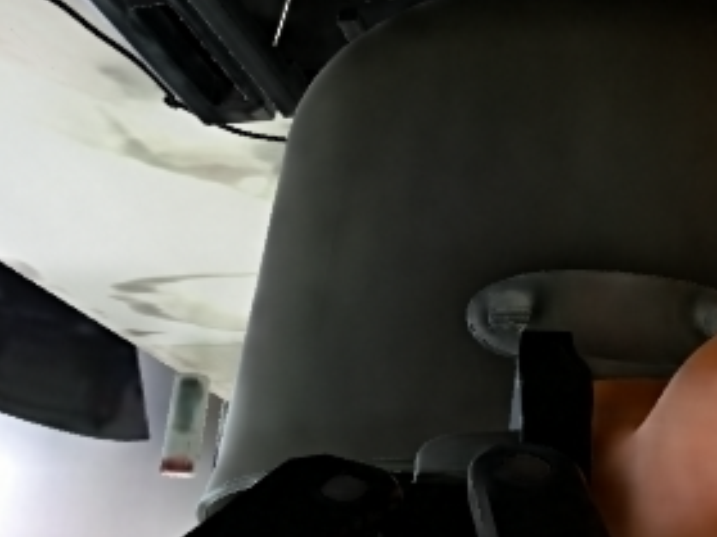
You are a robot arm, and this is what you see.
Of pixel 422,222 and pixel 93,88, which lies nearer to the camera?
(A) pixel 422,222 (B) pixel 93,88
(A) pixel 422,222
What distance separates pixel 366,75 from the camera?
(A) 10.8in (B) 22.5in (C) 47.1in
(A) 10.8in
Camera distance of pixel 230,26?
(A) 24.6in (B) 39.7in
(A) 24.6in
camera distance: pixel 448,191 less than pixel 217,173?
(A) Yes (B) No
(A) Yes
